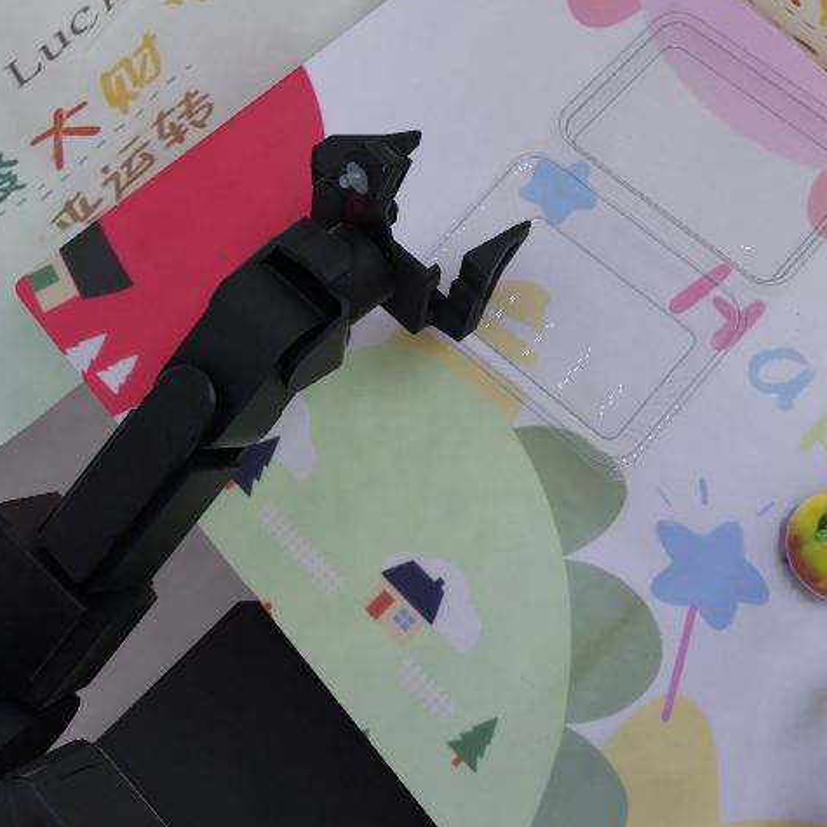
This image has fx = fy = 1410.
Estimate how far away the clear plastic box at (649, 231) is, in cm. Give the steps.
Physical size ≈ 21.3 cm
Edge pixels: (543, 141), (758, 323)
Size in the image = √((758 - 543)² + (323 - 141)²) = 282 px
Depth = focal length × physical size / size in the image = 1410 × 21.3 / 282 = 106.5 cm
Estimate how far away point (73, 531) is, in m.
0.85
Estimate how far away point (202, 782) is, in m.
1.42
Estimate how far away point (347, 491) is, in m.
1.04
